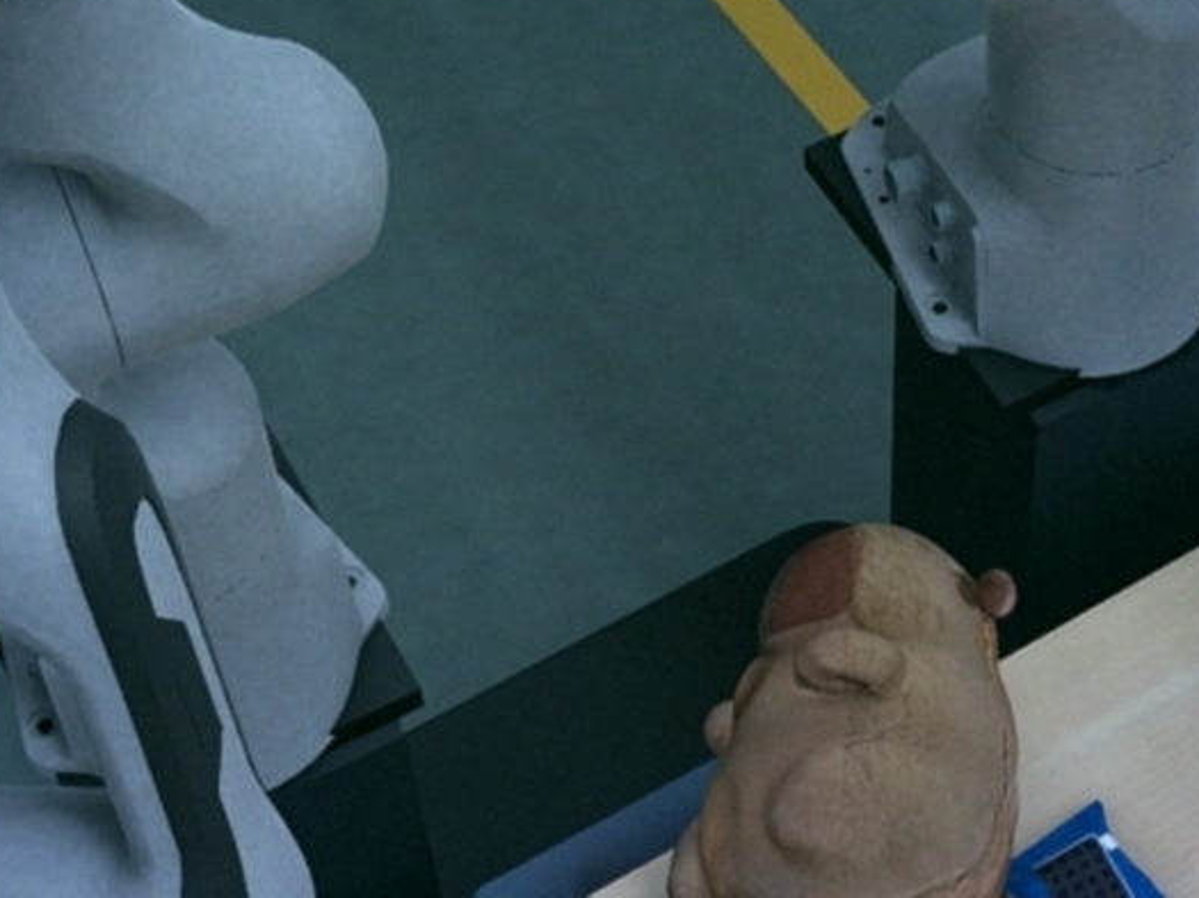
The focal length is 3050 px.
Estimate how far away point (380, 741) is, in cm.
146.3
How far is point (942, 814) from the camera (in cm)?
130.1
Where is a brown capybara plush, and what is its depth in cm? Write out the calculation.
Location: (905, 640)
Edge pixels: (710, 710), (1011, 710)
Apparent size = 1011 − 710 = 301 px
True size ≈ 14.1 cm
Distance = focal length × true size / apparent size = 3050 × 14.1 / 301 = 142.9 cm
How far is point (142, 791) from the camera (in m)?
0.971
